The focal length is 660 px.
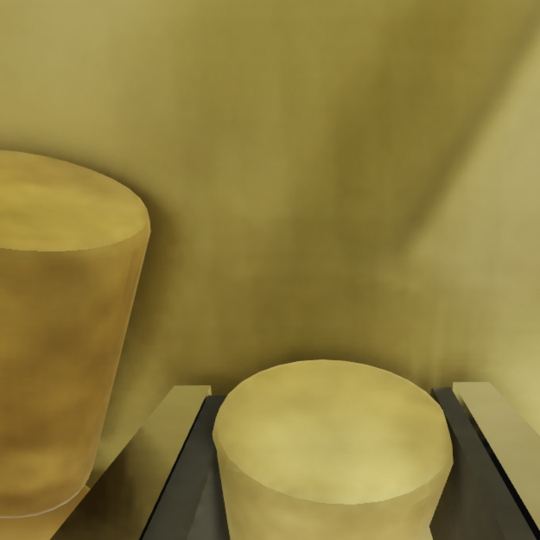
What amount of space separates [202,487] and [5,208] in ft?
0.096

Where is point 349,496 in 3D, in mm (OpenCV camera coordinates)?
(6, 18, 51)

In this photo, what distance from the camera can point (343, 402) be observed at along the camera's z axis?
63 millimetres

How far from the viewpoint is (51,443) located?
6.8 cm

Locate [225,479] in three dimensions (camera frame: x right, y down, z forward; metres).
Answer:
(-0.004, 0.019, 0.057)

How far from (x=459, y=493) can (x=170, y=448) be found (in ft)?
0.084

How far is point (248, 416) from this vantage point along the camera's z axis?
0.198 ft

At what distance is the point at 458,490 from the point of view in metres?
0.055

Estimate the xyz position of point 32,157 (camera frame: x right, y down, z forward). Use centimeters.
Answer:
(-2.4, -1.1, 7.3)

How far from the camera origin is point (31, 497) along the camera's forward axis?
0.071 m

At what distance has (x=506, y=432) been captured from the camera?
0.189ft

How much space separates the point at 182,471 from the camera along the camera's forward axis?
0.176ft

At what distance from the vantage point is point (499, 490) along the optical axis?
0.046m

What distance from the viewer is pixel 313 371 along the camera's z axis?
6.8 centimetres
